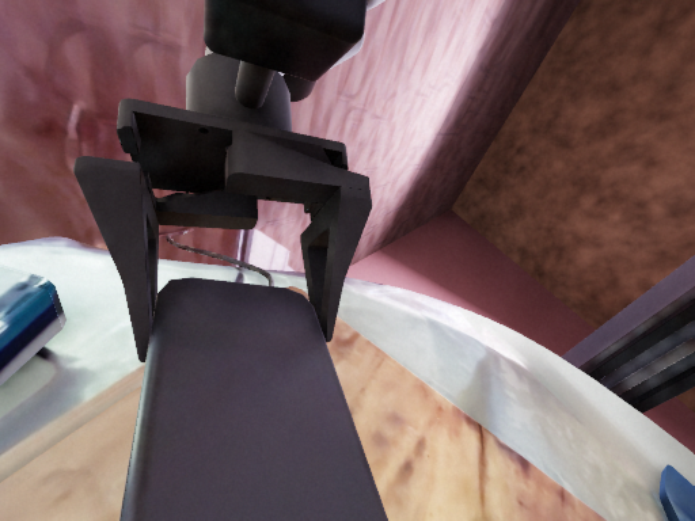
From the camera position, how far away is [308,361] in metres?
0.139

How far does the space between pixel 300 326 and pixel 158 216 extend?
0.096 meters

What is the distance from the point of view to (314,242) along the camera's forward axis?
7.26 inches

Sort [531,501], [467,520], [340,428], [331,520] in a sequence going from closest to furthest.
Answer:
[331,520]
[340,428]
[467,520]
[531,501]

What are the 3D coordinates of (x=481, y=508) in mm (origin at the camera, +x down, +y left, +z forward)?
(183, -99, 225)

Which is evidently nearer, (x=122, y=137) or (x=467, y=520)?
(x=122, y=137)

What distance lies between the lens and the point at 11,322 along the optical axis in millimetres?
197

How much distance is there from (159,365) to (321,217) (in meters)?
0.103

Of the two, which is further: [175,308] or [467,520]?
[467,520]

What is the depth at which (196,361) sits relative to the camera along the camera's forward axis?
11.9 centimetres

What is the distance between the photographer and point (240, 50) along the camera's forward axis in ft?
0.327

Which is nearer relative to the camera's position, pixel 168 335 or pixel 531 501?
pixel 168 335

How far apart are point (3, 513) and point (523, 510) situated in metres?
0.323

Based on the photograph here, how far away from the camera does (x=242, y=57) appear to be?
10.5cm

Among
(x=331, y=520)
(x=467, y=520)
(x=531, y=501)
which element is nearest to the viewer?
(x=331, y=520)

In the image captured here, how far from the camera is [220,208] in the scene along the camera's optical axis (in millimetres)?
171

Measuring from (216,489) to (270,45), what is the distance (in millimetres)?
136

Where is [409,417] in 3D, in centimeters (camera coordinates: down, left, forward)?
(13.5, -5.3, 26.1)

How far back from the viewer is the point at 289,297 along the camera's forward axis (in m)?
0.169

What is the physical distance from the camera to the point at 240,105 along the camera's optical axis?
5.74 inches

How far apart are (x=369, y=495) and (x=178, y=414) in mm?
71

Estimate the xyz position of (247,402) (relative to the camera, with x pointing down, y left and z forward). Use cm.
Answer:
(5.3, 3.8, 11.4)

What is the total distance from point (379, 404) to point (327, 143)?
215 millimetres
